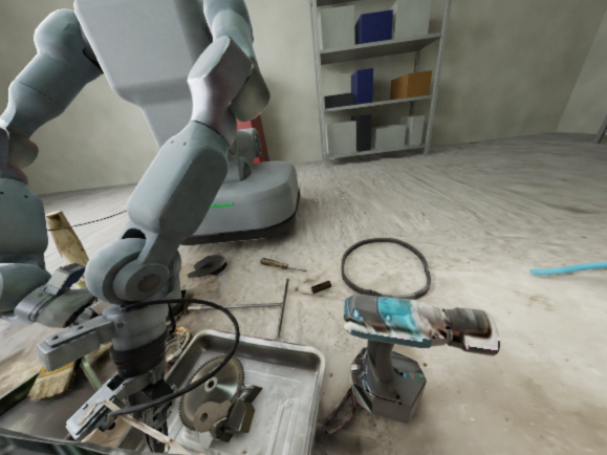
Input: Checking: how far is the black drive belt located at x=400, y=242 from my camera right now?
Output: 742 mm.
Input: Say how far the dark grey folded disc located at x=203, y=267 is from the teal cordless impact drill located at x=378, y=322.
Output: 689 mm.
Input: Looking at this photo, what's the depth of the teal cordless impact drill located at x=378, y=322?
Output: 258 mm.
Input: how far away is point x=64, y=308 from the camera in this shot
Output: 443 mm.
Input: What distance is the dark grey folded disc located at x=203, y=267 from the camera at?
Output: 762 mm.
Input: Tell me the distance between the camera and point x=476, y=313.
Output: 239 mm.
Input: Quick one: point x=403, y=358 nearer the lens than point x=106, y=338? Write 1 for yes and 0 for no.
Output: 0
